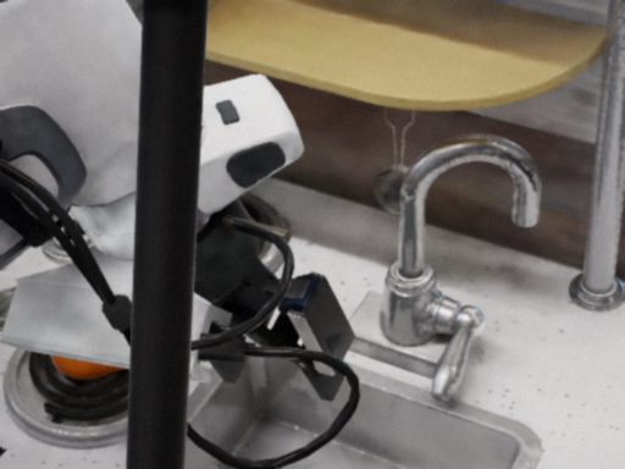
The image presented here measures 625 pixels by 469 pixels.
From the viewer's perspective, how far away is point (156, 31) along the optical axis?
14.14 inches

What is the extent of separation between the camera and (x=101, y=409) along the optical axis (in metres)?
1.062

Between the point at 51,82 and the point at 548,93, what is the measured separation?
466mm

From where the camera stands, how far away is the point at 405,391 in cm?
108.9

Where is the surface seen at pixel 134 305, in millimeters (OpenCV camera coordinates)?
(-46, 19, 383)

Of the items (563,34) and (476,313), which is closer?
(563,34)

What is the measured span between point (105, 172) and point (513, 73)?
1.088 feet

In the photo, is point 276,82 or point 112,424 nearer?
point 112,424

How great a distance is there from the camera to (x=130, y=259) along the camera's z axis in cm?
79.1

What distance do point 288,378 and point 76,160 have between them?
0.444 meters

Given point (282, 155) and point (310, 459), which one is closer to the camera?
point (282, 155)

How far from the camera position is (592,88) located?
1.041m

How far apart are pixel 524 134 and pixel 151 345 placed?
78.0 centimetres

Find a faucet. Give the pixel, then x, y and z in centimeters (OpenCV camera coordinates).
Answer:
(429, 160), at (7.9, -5.0, 100.4)

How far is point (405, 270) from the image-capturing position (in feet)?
3.498

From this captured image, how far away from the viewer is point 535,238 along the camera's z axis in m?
1.188

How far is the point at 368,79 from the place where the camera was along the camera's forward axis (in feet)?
3.172

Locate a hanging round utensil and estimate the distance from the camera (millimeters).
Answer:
(390, 176), 1141 millimeters

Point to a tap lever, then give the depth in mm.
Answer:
(454, 321), 1079 mm

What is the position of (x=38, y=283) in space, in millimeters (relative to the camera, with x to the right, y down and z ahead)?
(-149, 27, 801)
